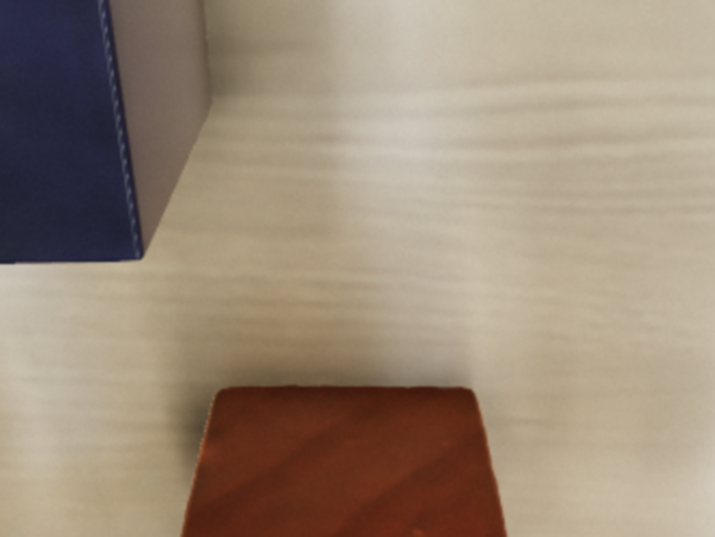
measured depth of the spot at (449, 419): 14.5 cm
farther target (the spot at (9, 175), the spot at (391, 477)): the spot at (391, 477)
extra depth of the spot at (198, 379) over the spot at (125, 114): 7.8 cm
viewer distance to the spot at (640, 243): 13.9 cm
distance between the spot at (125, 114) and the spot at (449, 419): 9.0 cm
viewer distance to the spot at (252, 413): 14.5 cm
